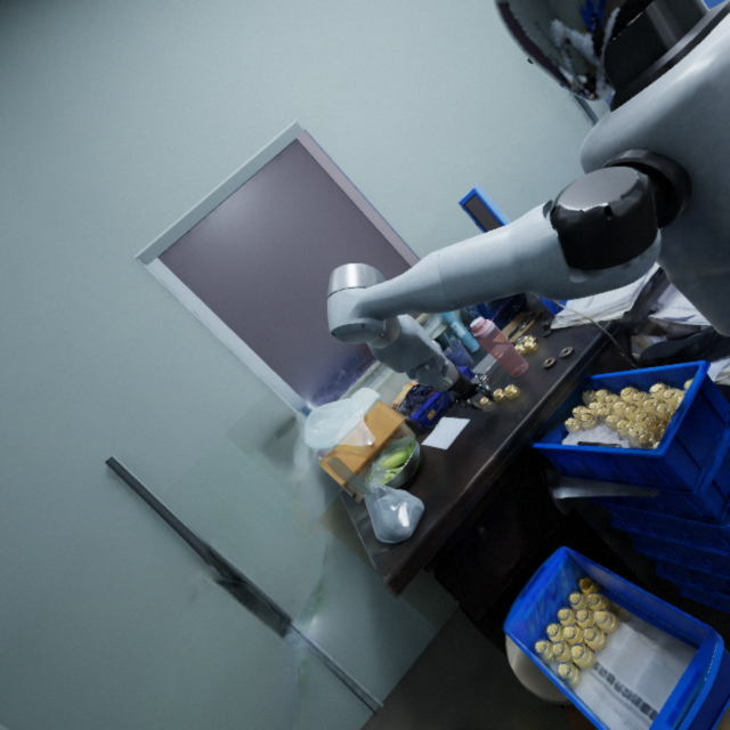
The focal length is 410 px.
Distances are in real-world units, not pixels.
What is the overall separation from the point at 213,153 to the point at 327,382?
37.49 inches

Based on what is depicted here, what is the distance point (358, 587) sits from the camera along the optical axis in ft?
5.44

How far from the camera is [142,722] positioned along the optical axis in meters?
1.47

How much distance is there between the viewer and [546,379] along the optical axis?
44.52 inches

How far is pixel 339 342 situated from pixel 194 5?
1.34 meters

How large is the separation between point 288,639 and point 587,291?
5.520 feet

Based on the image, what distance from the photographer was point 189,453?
1.51m

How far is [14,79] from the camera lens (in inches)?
54.43

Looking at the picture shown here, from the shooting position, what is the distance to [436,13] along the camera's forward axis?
174.7cm

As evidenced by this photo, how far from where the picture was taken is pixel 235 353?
5.066ft

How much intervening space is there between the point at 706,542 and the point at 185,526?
1526mm

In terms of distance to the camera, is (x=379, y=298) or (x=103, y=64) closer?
(x=379, y=298)

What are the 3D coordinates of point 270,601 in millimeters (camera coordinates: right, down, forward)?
(-355, 893, 1563)

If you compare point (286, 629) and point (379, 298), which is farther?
point (286, 629)

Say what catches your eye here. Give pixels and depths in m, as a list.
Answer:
- plastic bag (341,423): 1.411 m
- blue tray (710,699): 0.640 m
- blue stacked crate (651,544): 1.098 m

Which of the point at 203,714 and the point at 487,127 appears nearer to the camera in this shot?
the point at 203,714

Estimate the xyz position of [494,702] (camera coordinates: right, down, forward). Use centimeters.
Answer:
(42.3, 110.1, 135.4)

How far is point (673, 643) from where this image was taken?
75.2 cm
